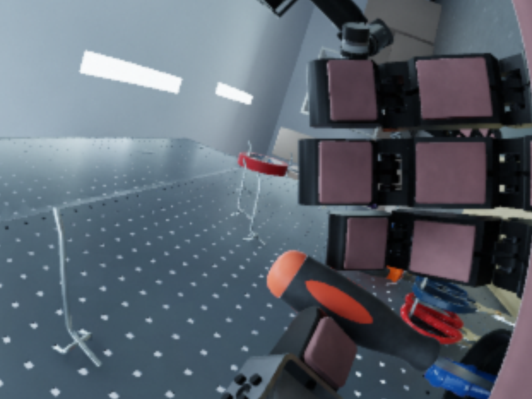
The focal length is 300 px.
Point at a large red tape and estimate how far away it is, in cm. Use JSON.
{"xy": [259, 163], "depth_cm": 60.2}
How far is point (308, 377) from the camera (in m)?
0.08
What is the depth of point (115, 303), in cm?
20.8
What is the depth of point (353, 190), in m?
0.11
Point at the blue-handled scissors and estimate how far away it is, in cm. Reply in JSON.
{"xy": [449, 298], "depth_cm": 26.0}
